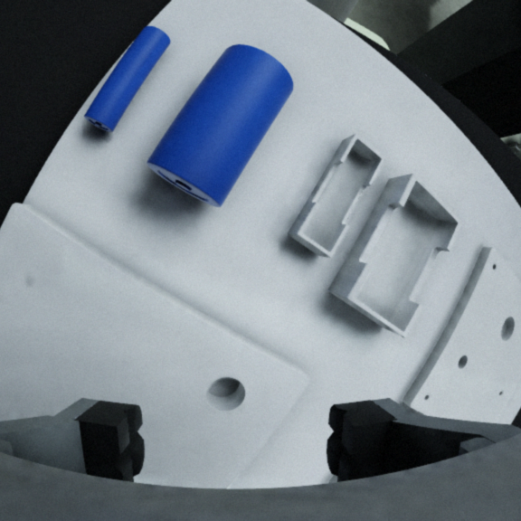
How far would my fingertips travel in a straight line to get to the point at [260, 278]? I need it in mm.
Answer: Approximately 81 mm
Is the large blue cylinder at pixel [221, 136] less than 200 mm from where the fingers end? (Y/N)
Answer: Y
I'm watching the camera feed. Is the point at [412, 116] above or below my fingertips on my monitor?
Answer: Above
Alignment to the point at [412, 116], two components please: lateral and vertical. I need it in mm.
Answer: Right 97 mm, up 128 mm
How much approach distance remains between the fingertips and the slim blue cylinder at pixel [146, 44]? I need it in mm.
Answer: Approximately 29 mm
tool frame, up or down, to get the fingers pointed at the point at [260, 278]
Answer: Up
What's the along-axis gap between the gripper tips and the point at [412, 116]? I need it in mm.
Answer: Approximately 66 mm
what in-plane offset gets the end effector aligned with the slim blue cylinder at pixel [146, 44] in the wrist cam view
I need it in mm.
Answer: Left 37 mm, up 136 mm
